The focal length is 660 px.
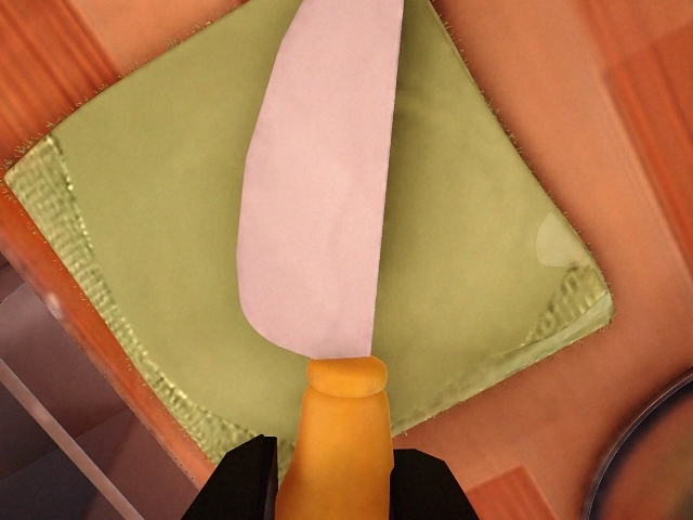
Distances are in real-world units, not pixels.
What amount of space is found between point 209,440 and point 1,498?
464 mm

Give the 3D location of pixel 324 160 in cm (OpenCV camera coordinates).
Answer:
(-0.4, -1.7, 11.5)

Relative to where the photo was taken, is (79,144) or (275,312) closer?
(275,312)

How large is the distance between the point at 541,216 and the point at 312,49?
0.068m

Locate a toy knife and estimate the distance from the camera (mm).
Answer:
[343, 439], 124 mm

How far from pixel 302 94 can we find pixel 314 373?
5.0 cm

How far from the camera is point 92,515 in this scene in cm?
42.8

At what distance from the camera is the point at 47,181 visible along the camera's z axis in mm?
145

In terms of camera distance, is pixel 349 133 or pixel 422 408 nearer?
pixel 349 133

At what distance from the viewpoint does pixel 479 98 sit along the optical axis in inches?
5.49

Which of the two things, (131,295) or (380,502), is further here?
(131,295)

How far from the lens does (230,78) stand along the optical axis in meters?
0.139

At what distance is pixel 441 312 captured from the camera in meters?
0.157

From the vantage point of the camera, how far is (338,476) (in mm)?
126

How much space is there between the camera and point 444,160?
0.145 meters

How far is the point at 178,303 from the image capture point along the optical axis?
156mm

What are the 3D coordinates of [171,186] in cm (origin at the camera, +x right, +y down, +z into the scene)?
(-3.9, -1.6, 14.7)

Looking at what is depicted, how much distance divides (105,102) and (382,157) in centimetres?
6.5
